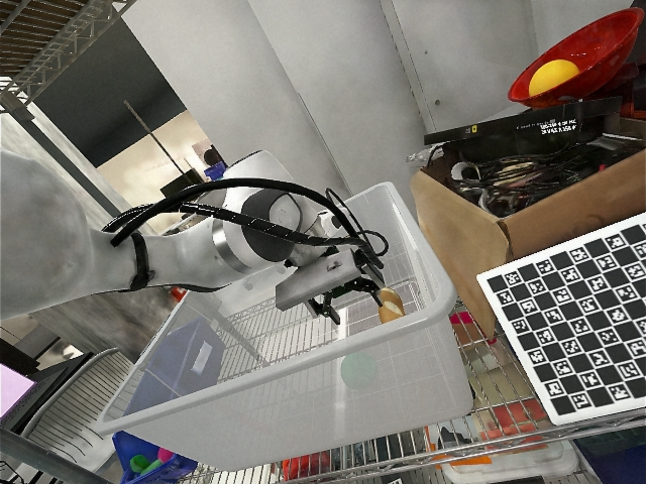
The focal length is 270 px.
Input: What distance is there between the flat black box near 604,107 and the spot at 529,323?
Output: 319 millimeters
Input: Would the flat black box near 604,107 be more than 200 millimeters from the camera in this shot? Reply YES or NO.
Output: YES
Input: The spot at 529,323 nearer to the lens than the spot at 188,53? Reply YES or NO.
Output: YES
